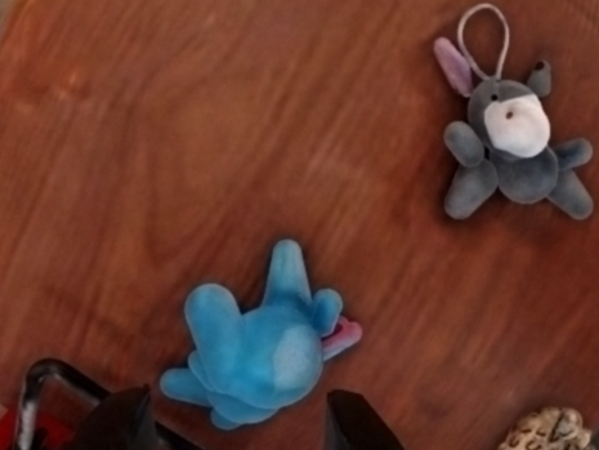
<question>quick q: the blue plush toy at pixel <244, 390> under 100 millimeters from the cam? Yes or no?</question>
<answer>no</answer>
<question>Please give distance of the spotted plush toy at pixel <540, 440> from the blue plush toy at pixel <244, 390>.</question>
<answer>154 millimeters</answer>
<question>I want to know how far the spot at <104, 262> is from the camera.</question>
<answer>202 millimeters</answer>
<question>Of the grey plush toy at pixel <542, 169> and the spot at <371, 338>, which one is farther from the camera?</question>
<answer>the spot at <371, 338></answer>
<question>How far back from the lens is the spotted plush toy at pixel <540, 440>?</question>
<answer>206 millimeters</answer>
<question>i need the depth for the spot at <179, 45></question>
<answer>188 millimeters</answer>
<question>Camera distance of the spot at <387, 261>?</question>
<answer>211 millimeters</answer>
